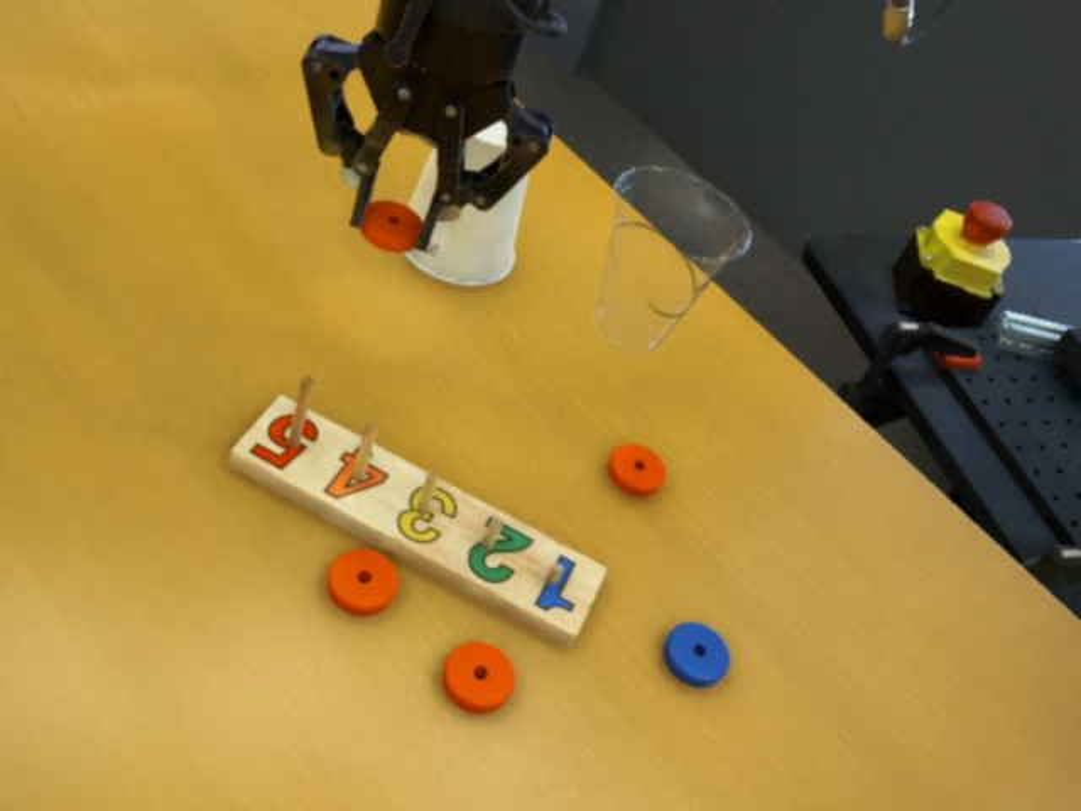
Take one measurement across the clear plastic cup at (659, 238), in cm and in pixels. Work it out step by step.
Physical span ≈ 11.6 cm
Opposite edges: (594, 309), (710, 184)
Apparent span = √((710 − 594)² + (309 − 184)²) = 171 px
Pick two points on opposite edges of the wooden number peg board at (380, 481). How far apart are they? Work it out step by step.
Physical span ≈ 21.4 cm
Opposite edges: (262, 416), (592, 600)
Apparent span = √((592 − 262)² + (600 − 416)²) = 378 px
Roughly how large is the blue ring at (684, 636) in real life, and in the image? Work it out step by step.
Physical span ≈ 3.8 cm
Opposite edges: (670, 630), (720, 680)
Apparent span = √((720 − 670)² + (680 − 630)²) = 71 px
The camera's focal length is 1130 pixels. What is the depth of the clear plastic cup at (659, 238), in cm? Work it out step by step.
Depth = focal length × physical span / apparent span = 1130 × 11.6 / 171 = 76.7 cm
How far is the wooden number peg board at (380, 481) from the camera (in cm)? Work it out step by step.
Depth = focal length × physical span / apparent span = 1130 × 21.4 / 378 = 64.0 cm
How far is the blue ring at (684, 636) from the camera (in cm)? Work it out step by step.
Depth = focal length × physical span / apparent span = 1130 × 3.8 / 71 = 60.5 cm
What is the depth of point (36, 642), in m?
0.528
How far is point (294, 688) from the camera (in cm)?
55.1
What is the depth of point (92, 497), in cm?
59.0
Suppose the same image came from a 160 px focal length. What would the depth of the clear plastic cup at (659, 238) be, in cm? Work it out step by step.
Depth = focal length × physical span / apparent span = 160 × 11.6 / 171 = 10.9 cm
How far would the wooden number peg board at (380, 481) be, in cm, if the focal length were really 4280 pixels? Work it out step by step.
Depth = focal length × physical span / apparent span = 4280 × 21.4 / 378 = 242.3 cm
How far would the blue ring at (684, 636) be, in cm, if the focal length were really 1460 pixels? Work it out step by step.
Depth = focal length × physical span / apparent span = 1460 × 3.8 / 71 = 78.1 cm
